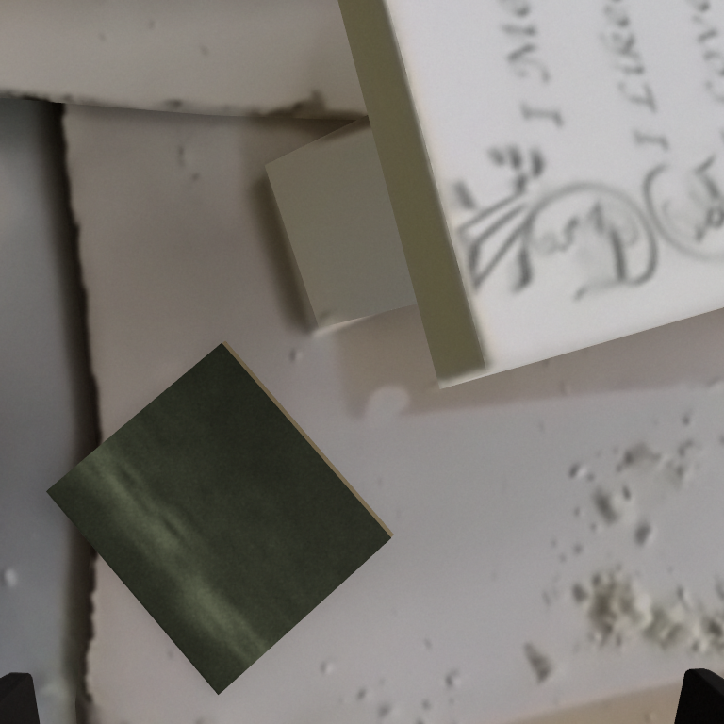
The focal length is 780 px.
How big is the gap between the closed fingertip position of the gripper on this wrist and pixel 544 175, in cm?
10.5

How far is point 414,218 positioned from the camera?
0.154 meters

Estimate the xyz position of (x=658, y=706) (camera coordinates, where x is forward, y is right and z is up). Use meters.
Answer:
(0.232, 0.088, -0.102)

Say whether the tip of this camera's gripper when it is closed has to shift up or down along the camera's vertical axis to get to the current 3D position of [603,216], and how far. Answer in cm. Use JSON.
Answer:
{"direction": "up", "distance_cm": 7.8}

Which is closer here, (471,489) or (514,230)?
(514,230)

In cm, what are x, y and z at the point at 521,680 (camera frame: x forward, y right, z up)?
(23.1, 4.7, -9.4)

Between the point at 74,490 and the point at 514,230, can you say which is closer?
the point at 514,230

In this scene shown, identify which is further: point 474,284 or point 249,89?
point 249,89

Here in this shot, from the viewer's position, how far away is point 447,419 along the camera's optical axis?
238mm

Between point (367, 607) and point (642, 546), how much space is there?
0.085 meters

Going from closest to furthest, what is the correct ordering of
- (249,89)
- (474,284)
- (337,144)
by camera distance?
(474,284) → (337,144) → (249,89)

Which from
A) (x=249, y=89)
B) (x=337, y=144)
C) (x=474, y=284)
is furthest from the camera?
(x=249, y=89)

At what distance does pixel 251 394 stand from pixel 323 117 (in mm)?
88

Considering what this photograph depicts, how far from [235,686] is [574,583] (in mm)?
105

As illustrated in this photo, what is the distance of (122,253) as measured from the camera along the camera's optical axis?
238 millimetres

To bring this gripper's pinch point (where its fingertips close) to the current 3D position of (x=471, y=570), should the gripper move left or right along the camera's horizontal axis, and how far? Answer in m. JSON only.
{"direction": "right", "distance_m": 0.034}

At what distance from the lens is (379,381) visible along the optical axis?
238 mm

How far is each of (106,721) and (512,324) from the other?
0.554 ft

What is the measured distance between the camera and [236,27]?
0.791 feet

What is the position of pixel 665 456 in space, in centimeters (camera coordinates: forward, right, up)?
(24.0, 9.3, -2.9)

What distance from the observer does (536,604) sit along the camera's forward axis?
0.234 meters

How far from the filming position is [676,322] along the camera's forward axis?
0.244 meters

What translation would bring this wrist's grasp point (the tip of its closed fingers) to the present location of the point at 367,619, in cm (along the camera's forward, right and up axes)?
(12.2, 0.2, -2.8)

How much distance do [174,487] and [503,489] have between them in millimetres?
98

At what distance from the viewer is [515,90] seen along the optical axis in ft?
0.518

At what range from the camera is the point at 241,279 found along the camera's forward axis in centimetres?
23.9
